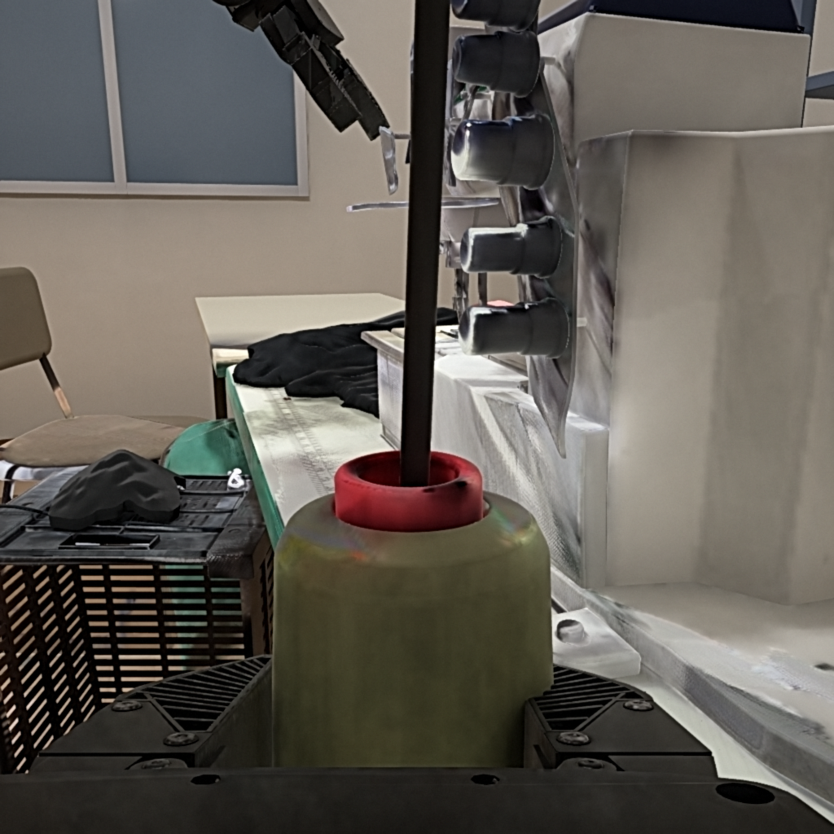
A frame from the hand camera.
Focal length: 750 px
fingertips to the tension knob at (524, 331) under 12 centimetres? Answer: no
